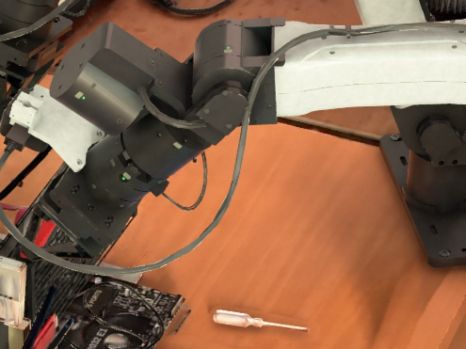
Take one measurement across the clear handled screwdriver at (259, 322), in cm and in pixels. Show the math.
Real size: about 8.8 cm
Endpoints: (213, 315), (308, 330)
Size in the image = sqrt((308 - 213)^2 + (330 - 315)^2) = 96 px
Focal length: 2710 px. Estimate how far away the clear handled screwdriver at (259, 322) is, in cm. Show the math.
Depth = focal length * real size / size in the image = 2710 * 8.8 / 96 = 248.4 cm
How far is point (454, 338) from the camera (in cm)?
279.3
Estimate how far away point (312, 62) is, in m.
2.056
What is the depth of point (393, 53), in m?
2.052
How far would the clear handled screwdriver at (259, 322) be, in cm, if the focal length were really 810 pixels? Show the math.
Depth = focal length * real size / size in the image = 810 * 8.8 / 96 = 74.3 cm
